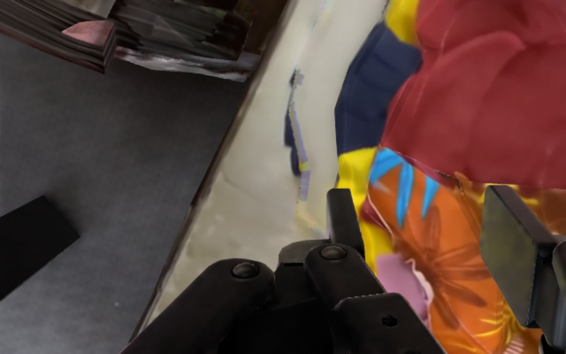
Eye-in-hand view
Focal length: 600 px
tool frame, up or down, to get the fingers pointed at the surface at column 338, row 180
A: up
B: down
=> B
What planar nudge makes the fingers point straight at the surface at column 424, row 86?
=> 19 mm to the right and 16 mm up
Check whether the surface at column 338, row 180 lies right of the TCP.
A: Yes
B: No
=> B
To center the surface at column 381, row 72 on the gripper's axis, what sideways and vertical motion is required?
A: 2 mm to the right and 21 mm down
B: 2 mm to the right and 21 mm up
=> B
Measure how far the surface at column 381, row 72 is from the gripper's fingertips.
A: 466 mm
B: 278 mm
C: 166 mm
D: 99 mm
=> D
